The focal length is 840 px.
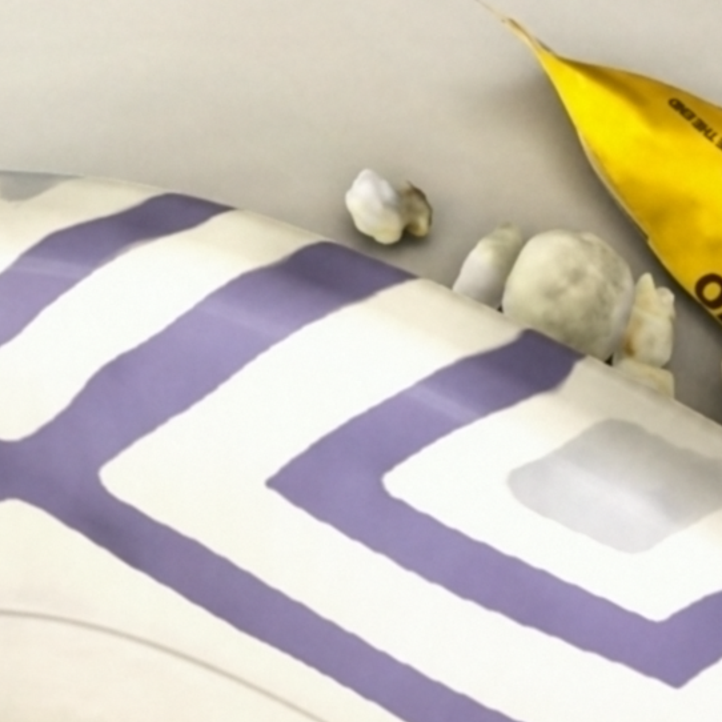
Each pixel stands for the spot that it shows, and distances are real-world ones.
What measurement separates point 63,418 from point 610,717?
4.3 centimetres

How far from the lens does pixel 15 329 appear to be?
0.06 metres

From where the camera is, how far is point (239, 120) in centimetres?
12.2

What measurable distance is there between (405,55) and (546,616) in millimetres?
107

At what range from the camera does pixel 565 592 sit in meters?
0.05

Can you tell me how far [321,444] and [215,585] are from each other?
0.02 metres

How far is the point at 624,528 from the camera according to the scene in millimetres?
47

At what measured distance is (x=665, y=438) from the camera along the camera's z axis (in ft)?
0.16

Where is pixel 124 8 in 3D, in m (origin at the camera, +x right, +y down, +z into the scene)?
(-0.045, -0.063, 0.143)

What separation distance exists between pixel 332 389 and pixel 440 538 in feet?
0.04

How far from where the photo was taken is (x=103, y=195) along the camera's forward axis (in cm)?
5.8

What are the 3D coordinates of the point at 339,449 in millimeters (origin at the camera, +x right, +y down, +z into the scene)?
(-1, 6, 55)

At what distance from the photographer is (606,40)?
0.461 ft

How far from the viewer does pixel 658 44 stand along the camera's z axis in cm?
14.1
